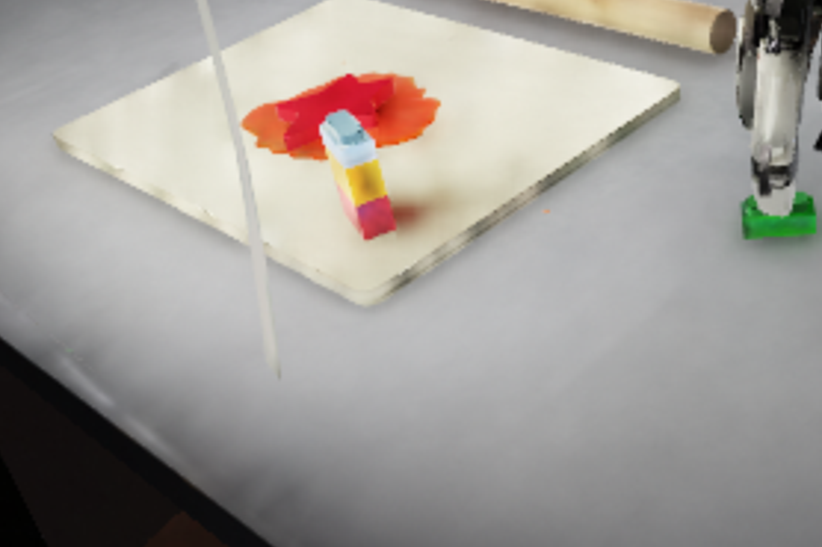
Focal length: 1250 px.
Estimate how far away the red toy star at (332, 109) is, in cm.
68.1
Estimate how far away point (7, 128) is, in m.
0.767
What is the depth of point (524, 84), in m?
0.696
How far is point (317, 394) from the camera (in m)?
0.501
